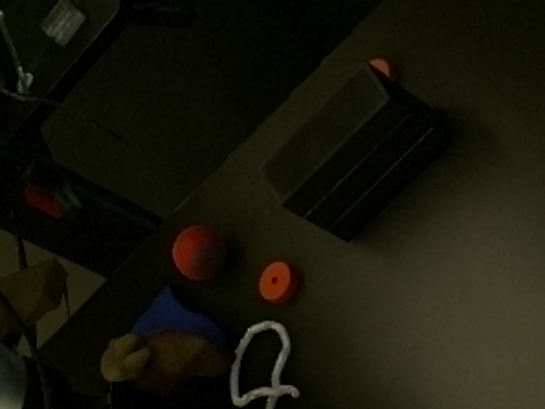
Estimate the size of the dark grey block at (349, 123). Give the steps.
Physical size ≈ 13.2 cm
Opposite edges: (275, 197), (392, 82)
Size in the image = √((392 − 275)² + (197 − 82)²) = 164 px
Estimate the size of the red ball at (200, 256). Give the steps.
Physical size ≈ 4.7 cm
Opposite edges: (187, 229), (211, 276)
Size in the image = √((211 − 187)² + (276 − 229)²) = 53 px
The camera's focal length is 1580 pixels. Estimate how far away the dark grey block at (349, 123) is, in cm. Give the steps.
Distance = focal length × physical size / size in the image = 1580 × 13.2 / 164 = 127.2 cm
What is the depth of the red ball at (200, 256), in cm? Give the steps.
Distance = focal length × physical size / size in the image = 1580 × 4.7 / 53 = 140.1 cm
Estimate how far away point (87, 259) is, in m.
1.867
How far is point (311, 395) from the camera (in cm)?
129.5
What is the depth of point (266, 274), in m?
1.368
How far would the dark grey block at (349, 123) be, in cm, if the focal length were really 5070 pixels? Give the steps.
Distance = focal length × physical size / size in the image = 5070 × 13.2 / 164 = 408.1 cm
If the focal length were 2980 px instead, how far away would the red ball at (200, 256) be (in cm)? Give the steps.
Distance = focal length × physical size / size in the image = 2980 × 4.7 / 53 = 264.3 cm
